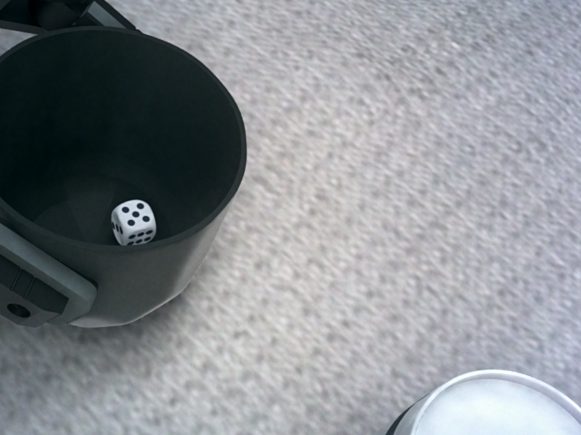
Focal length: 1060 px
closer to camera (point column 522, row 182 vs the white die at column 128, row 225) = white die at column 128, row 225
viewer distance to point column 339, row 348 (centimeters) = 34.2
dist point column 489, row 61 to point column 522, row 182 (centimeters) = 5.9
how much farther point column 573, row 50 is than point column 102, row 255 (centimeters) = 18.5
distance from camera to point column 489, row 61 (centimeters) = 43.1
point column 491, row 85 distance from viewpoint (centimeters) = 42.5
